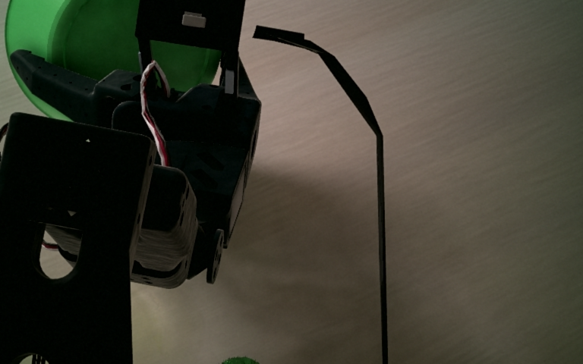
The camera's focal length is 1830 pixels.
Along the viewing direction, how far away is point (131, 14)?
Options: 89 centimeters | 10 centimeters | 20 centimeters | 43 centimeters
89 centimeters
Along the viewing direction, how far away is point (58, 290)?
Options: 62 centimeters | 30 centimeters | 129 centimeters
62 centimeters
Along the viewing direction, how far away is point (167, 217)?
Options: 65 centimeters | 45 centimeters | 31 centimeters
65 centimeters
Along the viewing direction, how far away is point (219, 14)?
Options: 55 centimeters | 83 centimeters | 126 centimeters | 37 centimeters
83 centimeters
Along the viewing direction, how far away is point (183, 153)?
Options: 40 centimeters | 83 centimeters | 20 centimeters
83 centimeters
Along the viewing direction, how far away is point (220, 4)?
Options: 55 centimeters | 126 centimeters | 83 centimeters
83 centimeters
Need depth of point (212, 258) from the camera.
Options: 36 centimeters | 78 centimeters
78 centimeters
